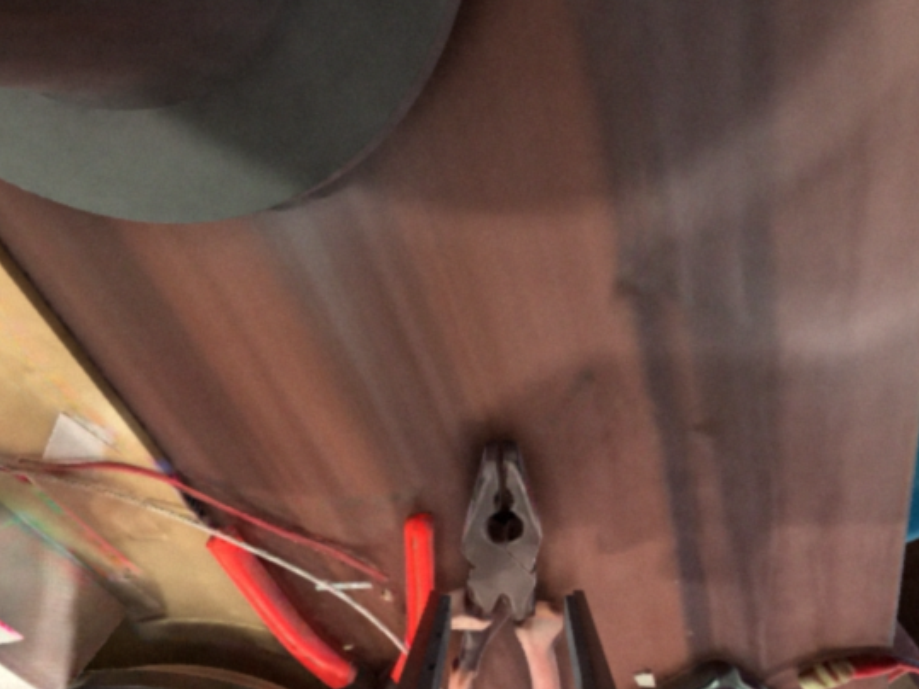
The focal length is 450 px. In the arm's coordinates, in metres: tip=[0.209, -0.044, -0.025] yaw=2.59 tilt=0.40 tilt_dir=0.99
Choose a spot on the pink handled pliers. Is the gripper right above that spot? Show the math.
Pink handled pliers: pixel (514, 567)
Spot straight below the gripper: (507, 566)
Gap right in the picture ≈ 0.001 m
Gap up in the picture ≈ 0.000 m
Picture right, in the arm's axes = (cos(yaw), sin(yaw)) = (cos(2.59), sin(2.59)) = (-0.852, 0.524)
Picture up, in the arm's axes = (-sin(yaw), cos(yaw)) = (-0.524, -0.852)
Move = gap right * picture right + gap up * picture up = 0.001 * (-0.852, 0.524) + 0.000 * (-0.524, -0.852) = (-0.001, 0.001) m
Target = tip + move = (0.209, -0.044) + (-0.001, 0.001) = (0.208, -0.043) m
Distance to move = sqrt((-0.001)^2 + 0.001^2) = 0.001 m
Lined up (within 0.02 m)? 0.001 < 0.02, so yes
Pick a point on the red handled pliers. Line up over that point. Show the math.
Red handled pliers: pixel (362, 688)
Spot straight below the gripper: (507, 566)
Gap right in the picture ≈ -0.070 m
Gap up in the picture ≈ -0.090 m
Picture right, in the arm's axes = (cos(yaw), sin(yaw)) = (cos(2.59), sin(2.59)) = (-0.852, 0.524)
Picture up, in the arm's axes = (-sin(yaw), cos(yaw)) = (-0.524, -0.852)
Move = gap right * picture right + gap up * picture up = -0.070 * (-0.852, 0.524) + (-0.090) * (-0.524, -0.852) = (0.107, 0.040) m
Target = tip + move = (0.209, -0.044) + (0.107, 0.040) = (0.316, -0.004) m
Distance to move = sqrt(0.107^2 + 0.040^2) = 0.114 m
Lined up to begin with (within 0.02 m)? 0.114 >= 0.02, so no
